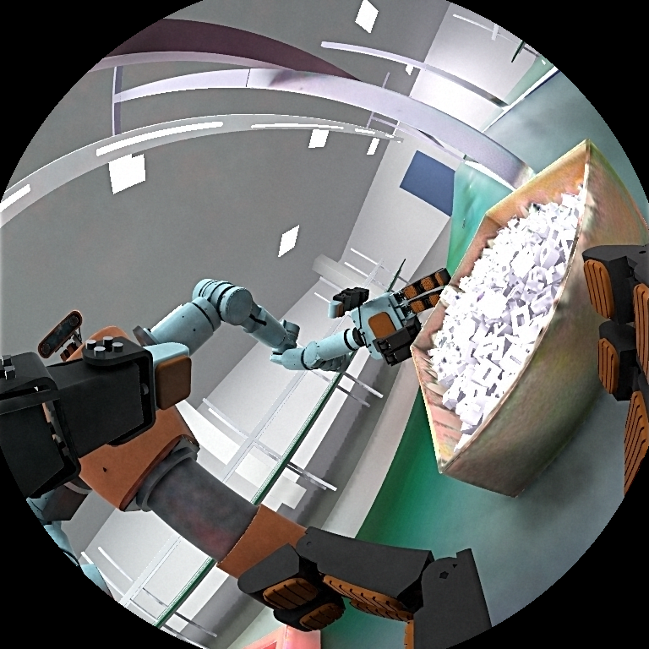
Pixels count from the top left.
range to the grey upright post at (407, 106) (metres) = 0.206
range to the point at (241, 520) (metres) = 0.264
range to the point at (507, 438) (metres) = 0.078
